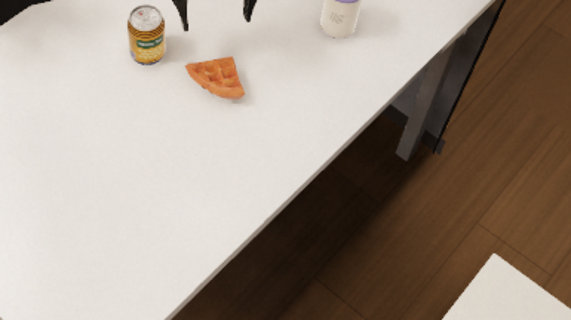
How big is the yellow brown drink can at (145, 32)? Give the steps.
True size ≈ 10.7 cm
Edge pixels: (144, 4), (148, 64)
Apparent size = sqrt((148 - 144)^2 + (64 - 4)^2) = 60 px
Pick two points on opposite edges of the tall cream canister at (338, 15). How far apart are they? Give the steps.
True size ≈ 6.3 cm
Edge pixels: (321, 12), (357, 19)
Apparent size = sqrt((357 - 321)^2 + (19 - 12)^2) = 37 px
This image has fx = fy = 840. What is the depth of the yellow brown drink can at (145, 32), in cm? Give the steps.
Depth = focal length * true size / apparent size = 840 * 10.7 / 60 = 149.8 cm
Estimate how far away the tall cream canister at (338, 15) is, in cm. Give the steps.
Depth = focal length * true size / apparent size = 840 * 6.3 / 37 = 143.0 cm
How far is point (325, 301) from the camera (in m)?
1.994
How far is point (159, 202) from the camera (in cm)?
130.4
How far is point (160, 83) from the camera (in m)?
1.444
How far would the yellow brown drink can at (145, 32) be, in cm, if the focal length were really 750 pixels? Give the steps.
Depth = focal length * true size / apparent size = 750 * 10.7 / 60 = 133.7 cm
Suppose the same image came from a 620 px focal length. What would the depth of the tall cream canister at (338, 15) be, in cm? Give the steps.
Depth = focal length * true size / apparent size = 620 * 6.3 / 37 = 105.6 cm
